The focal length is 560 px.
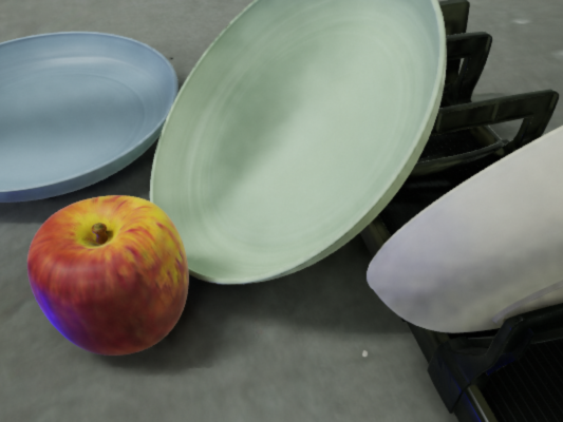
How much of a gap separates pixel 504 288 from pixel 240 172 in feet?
0.654

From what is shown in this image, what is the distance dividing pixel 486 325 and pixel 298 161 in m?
0.130

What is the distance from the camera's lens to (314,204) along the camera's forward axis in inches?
11.16

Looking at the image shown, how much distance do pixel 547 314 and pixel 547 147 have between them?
10.0 cm

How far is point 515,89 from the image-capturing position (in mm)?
442

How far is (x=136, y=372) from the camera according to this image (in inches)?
10.56

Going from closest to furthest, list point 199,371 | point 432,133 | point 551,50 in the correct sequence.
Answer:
point 199,371 < point 432,133 < point 551,50

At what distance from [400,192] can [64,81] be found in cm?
28.2

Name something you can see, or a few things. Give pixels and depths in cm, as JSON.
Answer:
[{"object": "blue plate", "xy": [37, 109], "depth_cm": 41.7}]

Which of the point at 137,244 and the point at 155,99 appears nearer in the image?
the point at 137,244

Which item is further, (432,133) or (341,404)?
(432,133)

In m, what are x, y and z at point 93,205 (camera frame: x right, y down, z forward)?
(-0.090, -0.003, 0.264)

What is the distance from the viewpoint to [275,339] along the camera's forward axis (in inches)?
11.10

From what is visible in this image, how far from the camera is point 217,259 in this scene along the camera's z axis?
30.7 centimetres

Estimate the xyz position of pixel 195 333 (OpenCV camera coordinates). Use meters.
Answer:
(-0.044, 0.063, 0.284)

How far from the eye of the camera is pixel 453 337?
0.271 meters

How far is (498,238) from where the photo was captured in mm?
145

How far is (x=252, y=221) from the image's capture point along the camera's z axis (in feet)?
1.011
